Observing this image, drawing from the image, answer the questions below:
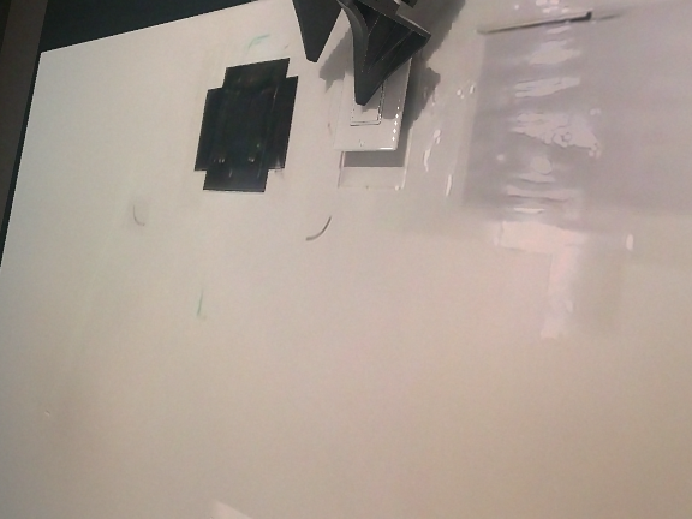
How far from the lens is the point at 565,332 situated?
14.07 inches

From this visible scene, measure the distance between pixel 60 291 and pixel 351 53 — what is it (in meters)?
0.574

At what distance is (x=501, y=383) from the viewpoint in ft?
1.238

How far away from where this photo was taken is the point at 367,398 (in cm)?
43.9

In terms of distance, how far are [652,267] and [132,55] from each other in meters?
0.705

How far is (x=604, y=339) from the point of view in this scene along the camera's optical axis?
34.3cm

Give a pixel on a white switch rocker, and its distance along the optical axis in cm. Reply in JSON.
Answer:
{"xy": [373, 111], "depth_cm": 43.6}

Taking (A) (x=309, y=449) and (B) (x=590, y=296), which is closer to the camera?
(B) (x=590, y=296)

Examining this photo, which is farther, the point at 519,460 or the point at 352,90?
the point at 352,90

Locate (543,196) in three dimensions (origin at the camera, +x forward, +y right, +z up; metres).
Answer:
(0.377, 0.149, 0.048)

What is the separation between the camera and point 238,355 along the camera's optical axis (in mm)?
530

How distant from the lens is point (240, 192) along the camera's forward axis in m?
0.557

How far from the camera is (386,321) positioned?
1.435 ft

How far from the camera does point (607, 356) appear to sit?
0.341 metres

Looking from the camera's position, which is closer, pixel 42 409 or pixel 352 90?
pixel 352 90

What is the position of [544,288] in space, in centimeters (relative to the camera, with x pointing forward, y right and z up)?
(36.8, 14.7, -2.2)

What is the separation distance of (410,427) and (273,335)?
0.556ft

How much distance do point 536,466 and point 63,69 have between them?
900 millimetres
